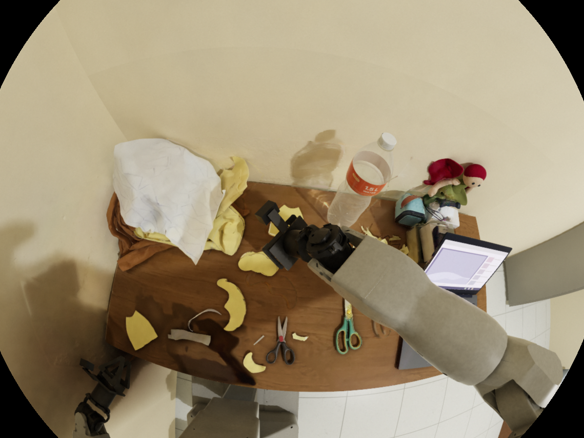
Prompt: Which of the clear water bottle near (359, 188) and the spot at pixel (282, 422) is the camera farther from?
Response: The spot at pixel (282, 422), by depth.

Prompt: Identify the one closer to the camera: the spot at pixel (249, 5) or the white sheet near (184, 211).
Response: The spot at pixel (249, 5), I think.

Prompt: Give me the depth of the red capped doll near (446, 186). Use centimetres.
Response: It's about 55.2 cm away.

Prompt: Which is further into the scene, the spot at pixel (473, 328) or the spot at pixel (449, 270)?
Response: The spot at pixel (449, 270) is deeper.

